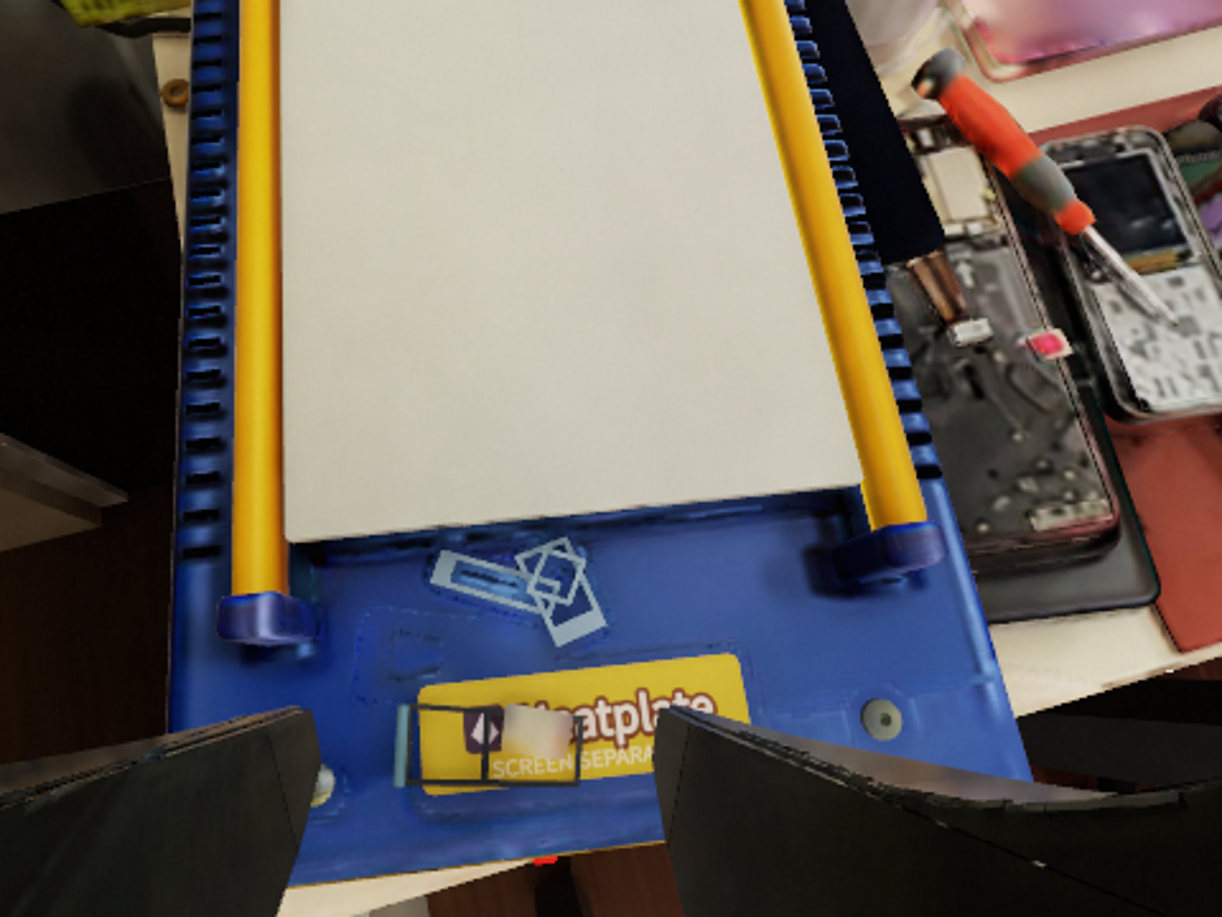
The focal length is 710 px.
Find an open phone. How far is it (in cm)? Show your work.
Position in the image: (1202, 352)
Edge pixels: (1097, 132), (1195, 417)
Span in pixels = √((1195 - 1097)² + (417 - 132)²) = 301 px
Physical span ≈ 11.2 cm
Depth = focal length × physical span / span in pixels = 710 × 11.2 / 301 = 26.4 cm
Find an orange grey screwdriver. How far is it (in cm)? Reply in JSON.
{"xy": [938, 72], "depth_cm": 25.4}
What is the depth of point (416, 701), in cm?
14.5
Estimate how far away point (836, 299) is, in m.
0.147
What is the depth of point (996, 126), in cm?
25.0
